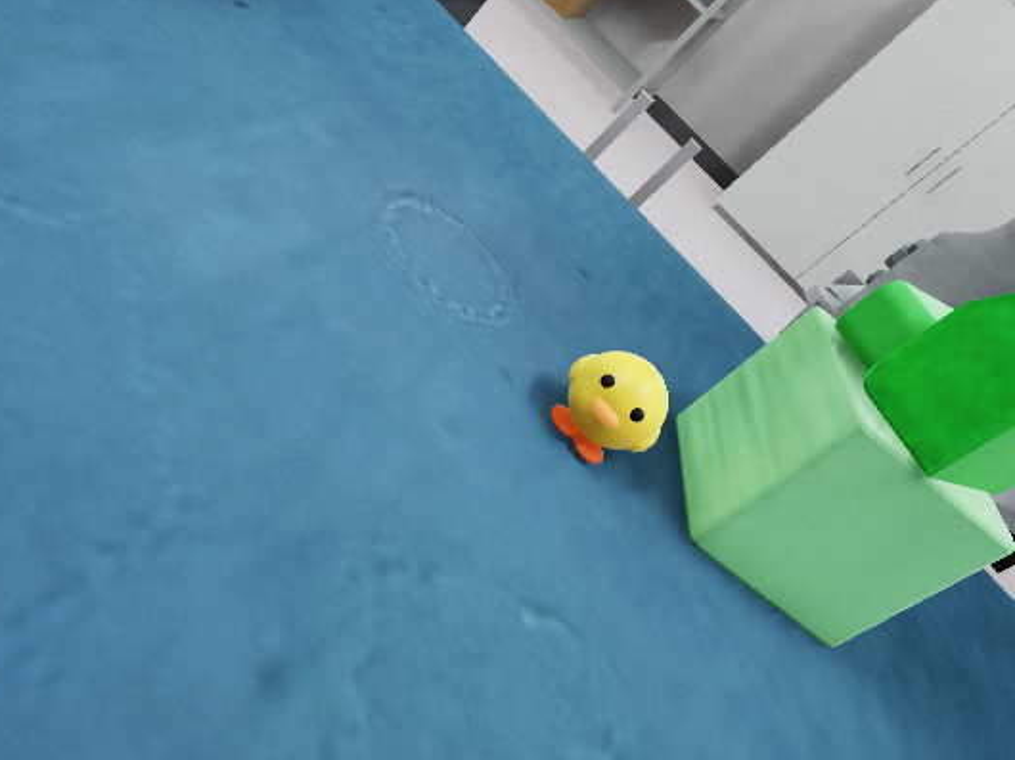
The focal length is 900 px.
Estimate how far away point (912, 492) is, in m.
0.273
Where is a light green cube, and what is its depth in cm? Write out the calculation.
Pixel: (830, 536)
Opposite edges: (737, 578), (897, 437)
Span in pixels = √((897 − 737)² + (578 − 437)²) = 213 px
Actual span ≈ 7.1 cm
Distance = focal length × actual span ÷ span in pixels = 900 × 7.1 ÷ 213 = 30.0 cm
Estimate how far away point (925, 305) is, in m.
0.287
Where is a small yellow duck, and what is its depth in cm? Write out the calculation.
Pixel: (629, 406)
Opposite edges: (586, 460), (636, 356)
Span in pixels = √((636 − 586)² + (460 − 356)²) = 115 px
Actual span ≈ 3.7 cm
Distance = focal length × actual span ÷ span in pixels = 900 × 3.7 ÷ 115 = 29.0 cm
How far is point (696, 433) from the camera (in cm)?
33.7
